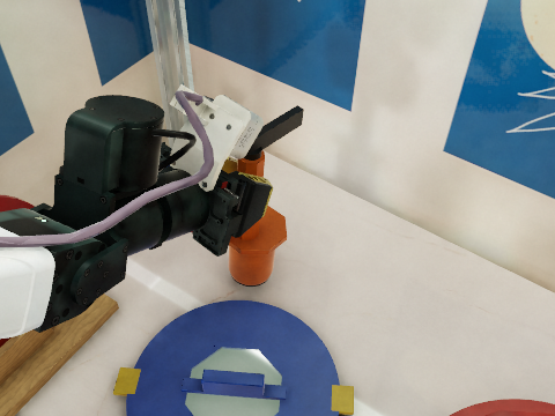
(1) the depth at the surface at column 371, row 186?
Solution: about 827 millimetres
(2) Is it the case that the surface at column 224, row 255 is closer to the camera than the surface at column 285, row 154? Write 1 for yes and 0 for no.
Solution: 1
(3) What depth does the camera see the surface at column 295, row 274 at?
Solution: about 752 millimetres
